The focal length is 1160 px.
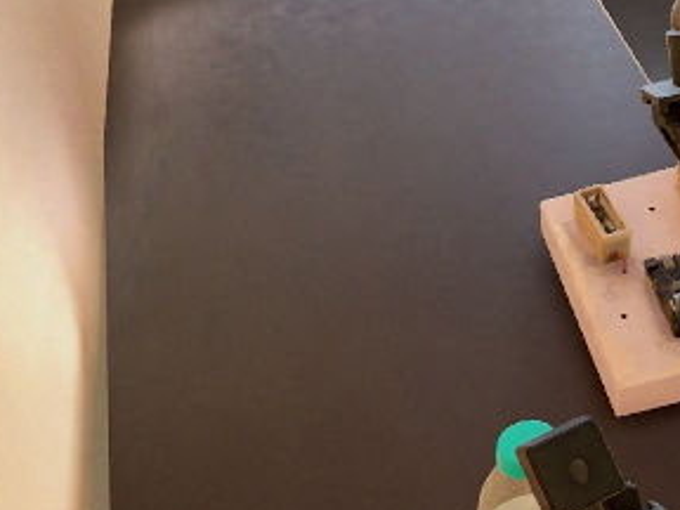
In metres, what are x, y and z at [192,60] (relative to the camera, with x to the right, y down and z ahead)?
(-0.194, -0.253, 1.545)

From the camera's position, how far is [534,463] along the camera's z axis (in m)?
0.578

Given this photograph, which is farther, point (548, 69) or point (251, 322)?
point (548, 69)

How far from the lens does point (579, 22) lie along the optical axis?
1.456 m

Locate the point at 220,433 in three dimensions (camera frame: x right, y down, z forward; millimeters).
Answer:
(-111, 165, 1064)

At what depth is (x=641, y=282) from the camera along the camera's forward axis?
1052 millimetres

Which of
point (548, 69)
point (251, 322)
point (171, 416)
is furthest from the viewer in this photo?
point (548, 69)

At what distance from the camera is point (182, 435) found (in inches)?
42.09

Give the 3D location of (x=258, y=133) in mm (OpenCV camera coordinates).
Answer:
(-98, -144, 1400)

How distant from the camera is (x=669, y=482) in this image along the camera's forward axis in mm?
944

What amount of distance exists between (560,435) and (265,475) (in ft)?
1.584

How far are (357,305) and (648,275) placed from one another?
284mm

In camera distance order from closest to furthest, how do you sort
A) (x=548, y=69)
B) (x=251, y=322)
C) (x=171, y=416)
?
(x=171, y=416) < (x=251, y=322) < (x=548, y=69)

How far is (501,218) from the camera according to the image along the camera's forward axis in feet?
3.994

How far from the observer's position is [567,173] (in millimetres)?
1252

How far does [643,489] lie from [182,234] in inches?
23.04

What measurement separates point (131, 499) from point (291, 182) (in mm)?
442

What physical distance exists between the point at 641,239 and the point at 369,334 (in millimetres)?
270

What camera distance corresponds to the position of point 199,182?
1349 mm

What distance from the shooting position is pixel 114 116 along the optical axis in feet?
4.852

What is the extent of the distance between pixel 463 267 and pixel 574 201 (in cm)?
13.5
